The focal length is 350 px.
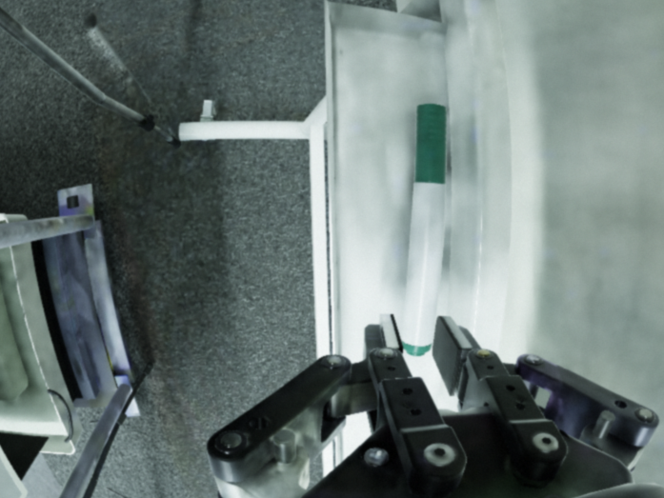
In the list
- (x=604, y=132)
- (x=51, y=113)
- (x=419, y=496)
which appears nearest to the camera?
(x=419, y=496)

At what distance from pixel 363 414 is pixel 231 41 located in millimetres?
855

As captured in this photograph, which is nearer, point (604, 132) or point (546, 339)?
point (604, 132)

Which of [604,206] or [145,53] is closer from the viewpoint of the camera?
[604,206]

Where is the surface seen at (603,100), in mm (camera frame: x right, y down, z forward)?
(336, -188, 309)

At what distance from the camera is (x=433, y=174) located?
168mm

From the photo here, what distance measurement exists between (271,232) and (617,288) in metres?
0.712

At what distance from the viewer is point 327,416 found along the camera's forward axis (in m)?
0.109

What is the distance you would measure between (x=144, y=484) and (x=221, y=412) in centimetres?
44.1

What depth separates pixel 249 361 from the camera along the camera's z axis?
33.88 inches

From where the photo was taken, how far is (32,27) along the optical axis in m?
0.564

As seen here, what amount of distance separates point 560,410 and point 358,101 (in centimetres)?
16.5

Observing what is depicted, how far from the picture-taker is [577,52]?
12.91 inches

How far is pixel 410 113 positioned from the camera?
0.579ft

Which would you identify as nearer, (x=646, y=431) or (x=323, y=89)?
(x=646, y=431)

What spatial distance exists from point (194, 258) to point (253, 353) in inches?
11.42

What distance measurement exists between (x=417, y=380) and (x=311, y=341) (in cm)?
83.4

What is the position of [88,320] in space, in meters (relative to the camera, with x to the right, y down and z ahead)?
(-0.596, 0.170, 0.687)

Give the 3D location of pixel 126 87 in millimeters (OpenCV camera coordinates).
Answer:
(-503, -400, 681)

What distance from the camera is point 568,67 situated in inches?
13.81

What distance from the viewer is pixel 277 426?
0.255ft

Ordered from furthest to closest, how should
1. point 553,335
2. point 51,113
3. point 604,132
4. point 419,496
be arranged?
point 51,113 → point 553,335 → point 604,132 → point 419,496

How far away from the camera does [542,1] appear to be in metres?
0.356
